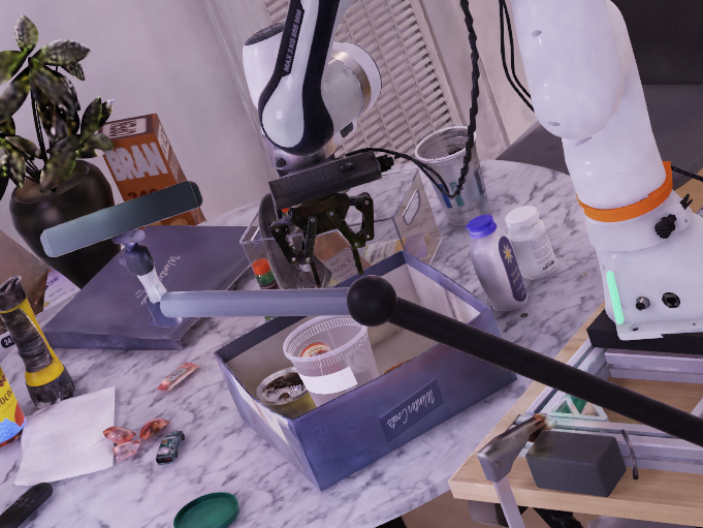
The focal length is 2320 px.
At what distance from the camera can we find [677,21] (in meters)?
4.311

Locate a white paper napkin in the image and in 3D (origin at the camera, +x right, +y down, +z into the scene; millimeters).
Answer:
(67,447), at (-408, 264, 3319)

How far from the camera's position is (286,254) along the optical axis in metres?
3.044

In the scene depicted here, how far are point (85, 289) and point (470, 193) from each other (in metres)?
0.657

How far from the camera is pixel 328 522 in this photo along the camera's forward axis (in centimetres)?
292.8

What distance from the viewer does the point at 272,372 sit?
322.4 centimetres

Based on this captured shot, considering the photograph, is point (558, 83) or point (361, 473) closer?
point (558, 83)

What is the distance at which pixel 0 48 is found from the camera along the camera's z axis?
4.168m

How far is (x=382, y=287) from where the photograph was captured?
2.284 metres

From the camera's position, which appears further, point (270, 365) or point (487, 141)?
point (487, 141)

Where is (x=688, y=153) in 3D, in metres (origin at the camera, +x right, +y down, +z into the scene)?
(0.593, -0.195, 4.103)

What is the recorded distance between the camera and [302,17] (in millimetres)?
2768

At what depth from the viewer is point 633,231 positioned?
2800mm

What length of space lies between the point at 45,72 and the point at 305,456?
3.595ft

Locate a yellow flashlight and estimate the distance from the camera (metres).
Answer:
(50, 382), 3.427 metres

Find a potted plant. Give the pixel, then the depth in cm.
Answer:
(72, 189), 384.3 cm

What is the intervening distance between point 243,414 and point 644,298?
2.142 ft

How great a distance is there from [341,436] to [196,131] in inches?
62.79

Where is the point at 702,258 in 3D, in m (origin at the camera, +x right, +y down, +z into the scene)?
(0.421, -0.006, 2.791)
